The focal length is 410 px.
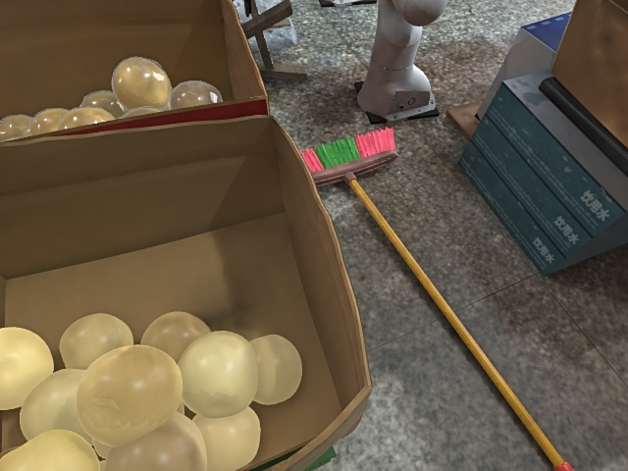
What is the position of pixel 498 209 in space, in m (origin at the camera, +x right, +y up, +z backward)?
(0.439, 0.062, -0.962)

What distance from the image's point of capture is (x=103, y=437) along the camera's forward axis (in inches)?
12.97

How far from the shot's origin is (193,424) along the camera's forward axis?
0.372 m

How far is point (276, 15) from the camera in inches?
40.45

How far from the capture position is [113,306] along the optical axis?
521 mm

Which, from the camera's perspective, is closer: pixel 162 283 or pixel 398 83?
pixel 162 283

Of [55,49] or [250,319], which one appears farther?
[55,49]

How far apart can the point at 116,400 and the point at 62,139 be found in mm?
263

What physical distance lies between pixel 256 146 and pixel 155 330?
0.807 feet

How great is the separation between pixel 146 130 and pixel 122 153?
0.134ft

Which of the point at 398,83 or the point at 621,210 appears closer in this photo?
the point at 621,210

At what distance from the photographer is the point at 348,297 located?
351mm

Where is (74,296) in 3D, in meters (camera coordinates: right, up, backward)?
(-0.312, -0.080, -0.526)

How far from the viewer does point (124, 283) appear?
1.769ft

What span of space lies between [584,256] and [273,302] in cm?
74.3

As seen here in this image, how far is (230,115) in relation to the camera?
0.481 meters

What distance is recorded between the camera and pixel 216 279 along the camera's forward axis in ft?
1.784
